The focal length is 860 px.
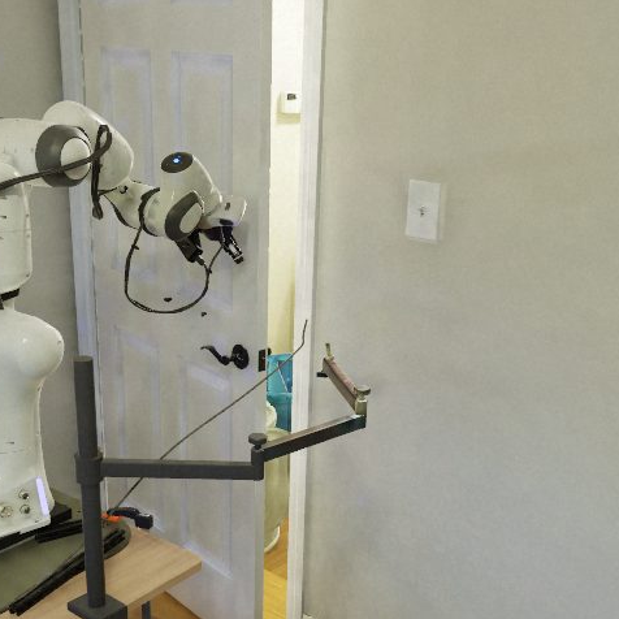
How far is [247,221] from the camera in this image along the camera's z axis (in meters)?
2.131

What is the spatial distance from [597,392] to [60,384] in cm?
177.5

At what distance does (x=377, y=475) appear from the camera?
216.0 cm

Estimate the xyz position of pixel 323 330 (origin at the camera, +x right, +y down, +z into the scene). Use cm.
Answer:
(3.9, 5.8, 219.5)

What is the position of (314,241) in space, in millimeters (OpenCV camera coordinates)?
(17, -162, 2144)

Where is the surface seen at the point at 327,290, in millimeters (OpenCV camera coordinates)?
(48, -43, 2164)

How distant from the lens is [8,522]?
5.175 ft

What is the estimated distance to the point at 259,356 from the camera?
7.191 ft

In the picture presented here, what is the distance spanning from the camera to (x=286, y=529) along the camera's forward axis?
3173 mm

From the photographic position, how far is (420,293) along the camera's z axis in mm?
1983

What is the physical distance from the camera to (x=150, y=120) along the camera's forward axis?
240.2 centimetres

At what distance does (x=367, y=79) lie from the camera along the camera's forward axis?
1.982 m

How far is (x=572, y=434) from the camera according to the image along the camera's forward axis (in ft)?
5.861

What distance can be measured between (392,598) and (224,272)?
37.50 inches
